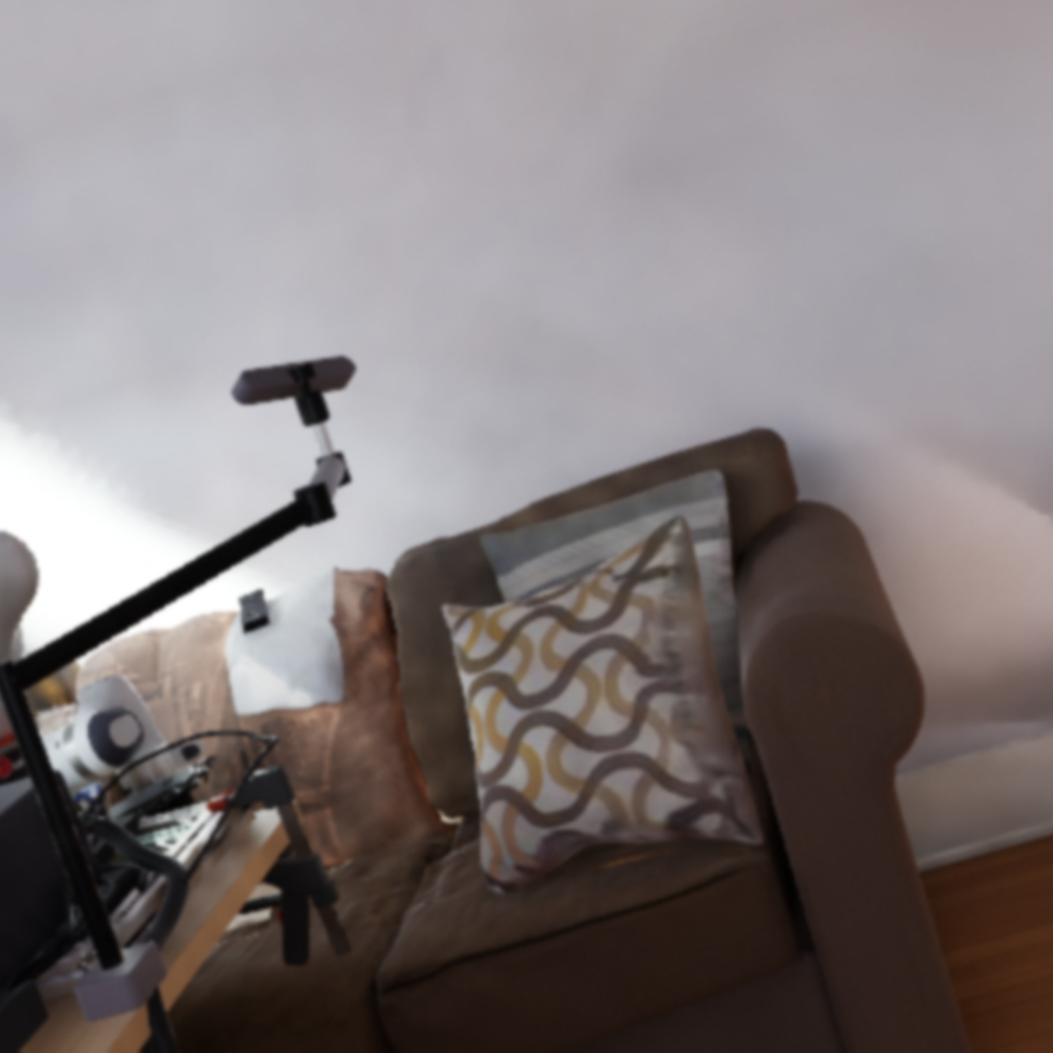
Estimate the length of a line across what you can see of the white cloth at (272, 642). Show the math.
Actual size ≈ 18.4 cm
Edges: (227, 648), (336, 635)
Apparent size = sqrt((336 - 227)^2 + (648 - 635)^2) = 110 px
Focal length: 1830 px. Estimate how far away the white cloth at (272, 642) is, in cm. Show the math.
Depth = focal length * actual size / apparent size = 1830 * 18.4 / 110 = 306.1 cm
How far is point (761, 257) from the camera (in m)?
3.16
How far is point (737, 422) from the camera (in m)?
3.21
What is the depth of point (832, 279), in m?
3.17
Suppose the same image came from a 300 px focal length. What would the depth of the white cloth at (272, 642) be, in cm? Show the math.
Depth = focal length * actual size / apparent size = 300 * 18.4 / 110 = 50.2 cm
